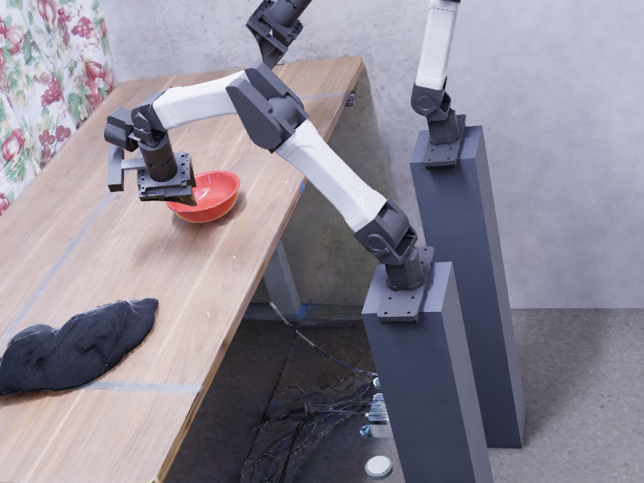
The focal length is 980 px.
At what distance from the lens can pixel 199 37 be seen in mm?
2706

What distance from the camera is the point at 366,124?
107.33 inches

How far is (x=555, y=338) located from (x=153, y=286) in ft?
4.490

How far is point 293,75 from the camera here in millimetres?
2593

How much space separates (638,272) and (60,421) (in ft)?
5.787

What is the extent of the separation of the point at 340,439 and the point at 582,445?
64.2cm

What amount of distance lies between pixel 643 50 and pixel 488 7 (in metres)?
0.392

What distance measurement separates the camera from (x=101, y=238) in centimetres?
210.8

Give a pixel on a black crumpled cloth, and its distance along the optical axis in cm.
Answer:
(61,361), 168.8 cm

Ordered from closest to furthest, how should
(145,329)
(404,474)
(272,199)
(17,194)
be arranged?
1. (145,329)
2. (404,474)
3. (272,199)
4. (17,194)

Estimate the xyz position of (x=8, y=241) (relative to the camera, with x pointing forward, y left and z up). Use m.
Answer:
(2.191, 0.702, -0.001)

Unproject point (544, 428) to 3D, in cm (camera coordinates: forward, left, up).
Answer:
(254.5, -57.9, -48.8)

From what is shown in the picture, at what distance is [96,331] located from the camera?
170.2cm

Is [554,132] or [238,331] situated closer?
[554,132]

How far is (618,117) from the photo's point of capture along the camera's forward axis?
251.2 cm

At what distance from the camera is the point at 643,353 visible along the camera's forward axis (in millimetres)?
2689

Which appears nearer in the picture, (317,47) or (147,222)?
(147,222)

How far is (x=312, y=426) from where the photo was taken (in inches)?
108.16
